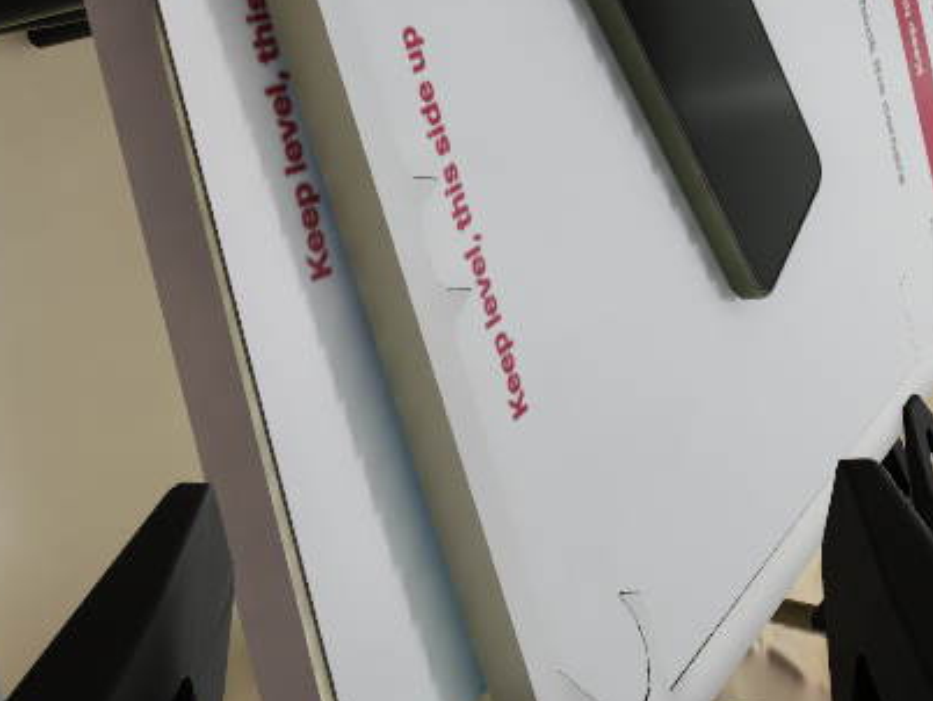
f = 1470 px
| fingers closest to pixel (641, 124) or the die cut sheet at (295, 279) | the die cut sheet at (295, 279) |
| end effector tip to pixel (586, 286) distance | 33 cm |
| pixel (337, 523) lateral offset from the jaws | left by 5 cm |
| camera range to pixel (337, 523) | 38 cm |
